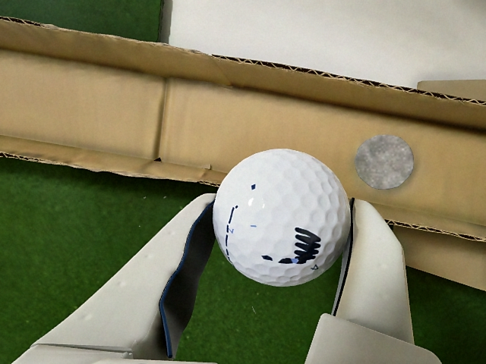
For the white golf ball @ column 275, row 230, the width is 4.0 centimetres.
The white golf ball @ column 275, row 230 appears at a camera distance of 8.4 centimetres.
